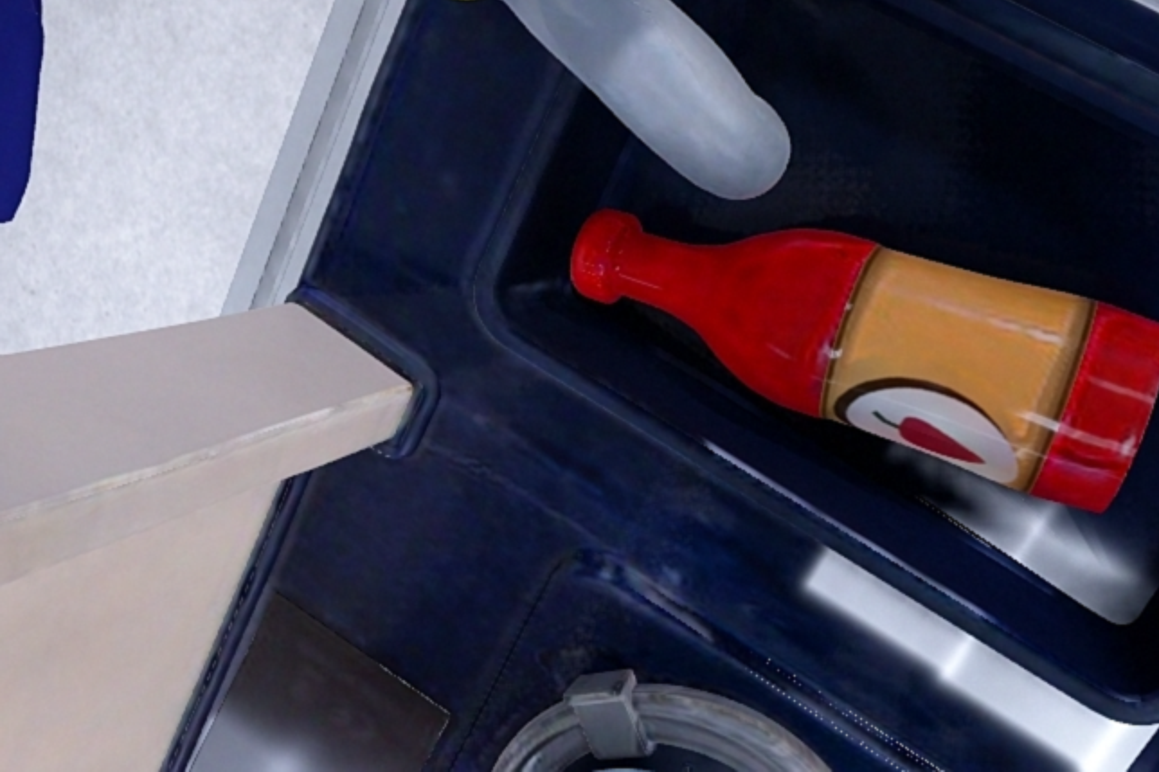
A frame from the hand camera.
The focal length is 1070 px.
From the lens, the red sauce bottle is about 6.3 in away.
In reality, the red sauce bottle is 1.2 in wide.
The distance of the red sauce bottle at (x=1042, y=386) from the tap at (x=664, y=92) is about 2.8 in.
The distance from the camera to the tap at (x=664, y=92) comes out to 5.5 in.
